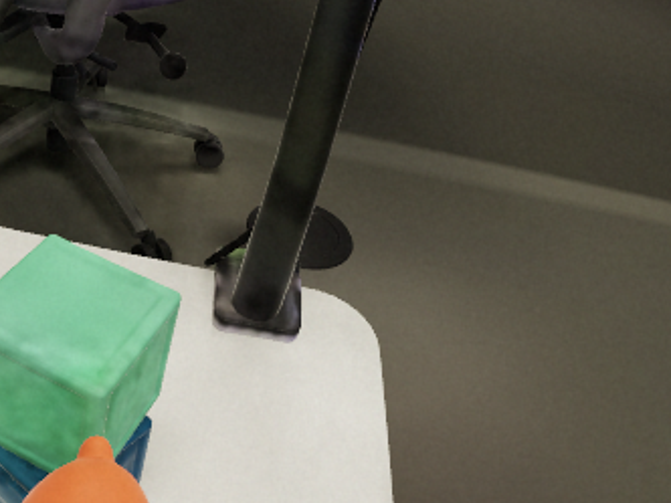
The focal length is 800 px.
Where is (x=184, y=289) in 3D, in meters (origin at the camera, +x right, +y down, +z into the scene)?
(-0.080, 0.021, 0.425)

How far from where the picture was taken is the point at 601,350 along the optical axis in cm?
150.0

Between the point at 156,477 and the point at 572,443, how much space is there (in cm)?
109.2

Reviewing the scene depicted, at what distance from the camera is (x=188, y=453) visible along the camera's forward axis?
34.4 cm

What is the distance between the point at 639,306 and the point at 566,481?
1.872ft

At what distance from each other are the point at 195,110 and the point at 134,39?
1.530ft

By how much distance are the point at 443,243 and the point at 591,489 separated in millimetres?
608

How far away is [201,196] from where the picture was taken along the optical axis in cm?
153.4

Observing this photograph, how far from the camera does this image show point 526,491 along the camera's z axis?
46.54 inches

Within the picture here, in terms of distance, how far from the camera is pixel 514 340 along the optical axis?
4.774ft

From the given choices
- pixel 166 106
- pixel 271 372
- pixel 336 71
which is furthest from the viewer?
pixel 166 106

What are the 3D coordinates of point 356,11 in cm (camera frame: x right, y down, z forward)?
(1.0, -9.5, 31.1)

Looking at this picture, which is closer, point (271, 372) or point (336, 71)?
point (336, 71)

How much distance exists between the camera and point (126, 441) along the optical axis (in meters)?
0.272

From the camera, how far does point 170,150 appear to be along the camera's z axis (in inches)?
64.17

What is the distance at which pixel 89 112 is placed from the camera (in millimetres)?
1416
